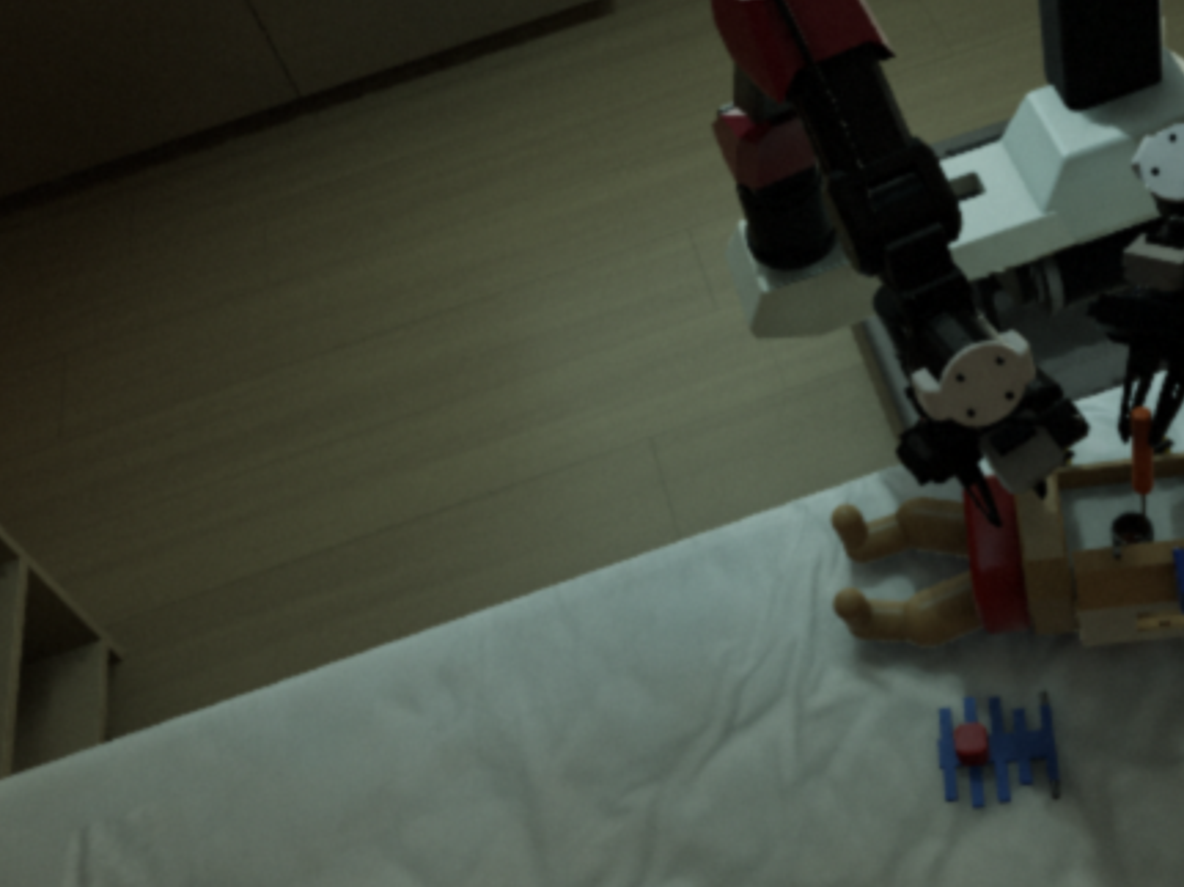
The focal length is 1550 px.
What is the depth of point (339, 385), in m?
2.386
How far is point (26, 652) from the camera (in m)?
2.045
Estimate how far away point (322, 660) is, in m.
2.049
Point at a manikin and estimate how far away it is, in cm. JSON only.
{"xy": [1078, 578], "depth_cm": 103.8}
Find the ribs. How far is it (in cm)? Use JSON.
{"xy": [979, 742], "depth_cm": 113.3}
